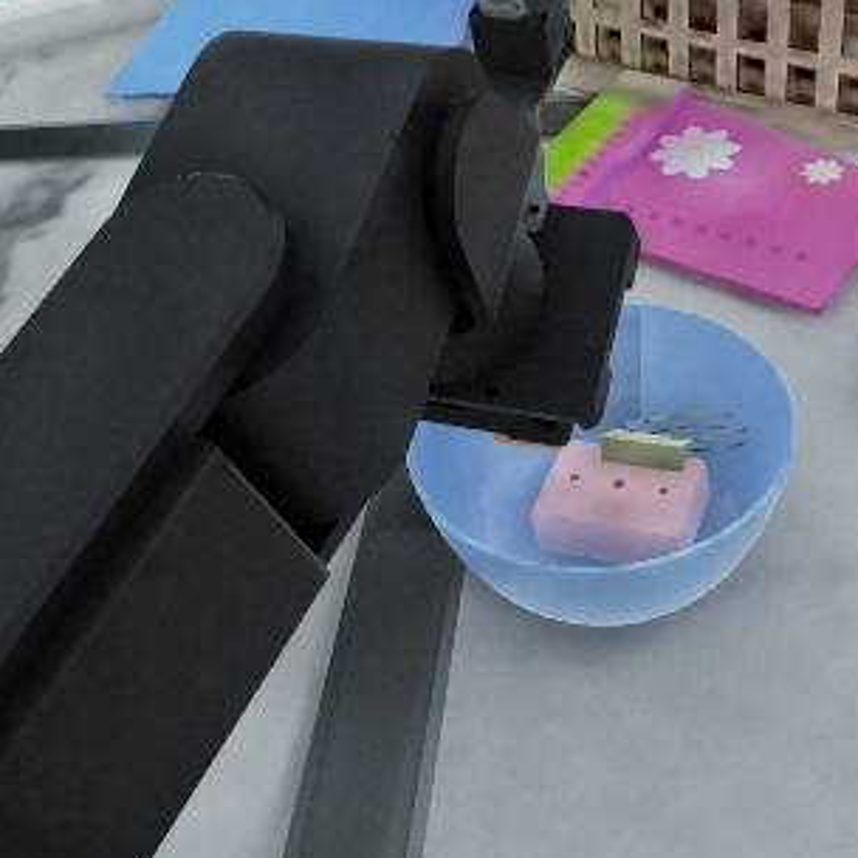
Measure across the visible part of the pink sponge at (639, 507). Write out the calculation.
Actual span ≈ 6.6 cm
Edge pixels: (542, 493), (702, 516)
Apparent span = √((702 - 542)² + (516 - 493)²) = 162 px
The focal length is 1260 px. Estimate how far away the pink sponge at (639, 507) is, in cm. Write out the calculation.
Depth = focal length × actual span / apparent span = 1260 × 6.6 / 162 = 51.3 cm
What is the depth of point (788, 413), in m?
0.48
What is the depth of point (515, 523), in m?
0.53
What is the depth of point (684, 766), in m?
0.45
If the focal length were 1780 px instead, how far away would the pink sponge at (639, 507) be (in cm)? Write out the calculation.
Depth = focal length × actual span / apparent span = 1780 × 6.6 / 162 = 72.5 cm
